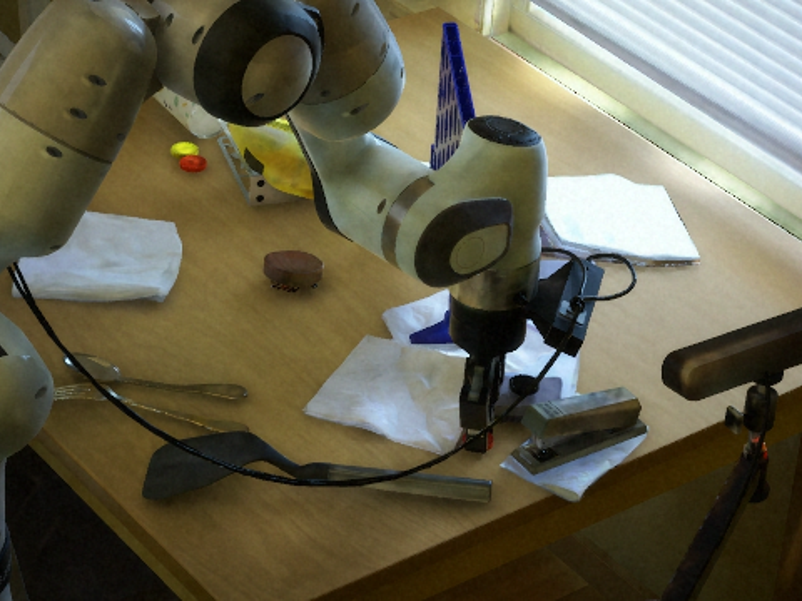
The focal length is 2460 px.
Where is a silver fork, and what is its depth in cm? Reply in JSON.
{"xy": [214, 426], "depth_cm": 244.9}
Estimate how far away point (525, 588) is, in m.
3.439
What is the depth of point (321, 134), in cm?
207.7
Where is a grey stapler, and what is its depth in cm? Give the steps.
Position in the image: (560, 419)
Endpoints: (563, 397), (585, 455)
Size in the image = √((585 - 563)² + (455 - 397)²) = 62 px
Real size ≈ 6.4 cm
Depth = focal length · real size / size in the image = 2460 · 6.4 / 62 = 253.9 cm
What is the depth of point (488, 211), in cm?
223.2
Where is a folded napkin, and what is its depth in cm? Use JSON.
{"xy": [575, 211], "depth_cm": 283.6}
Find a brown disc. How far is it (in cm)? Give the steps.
Position in the image: (304, 266)
Endpoints: (262, 271), (322, 271)
Size in the image = 322 - 262 = 60 px
Real size ≈ 6.5 cm
Depth = focal length · real size / size in the image = 2460 · 6.5 / 60 = 266.5 cm
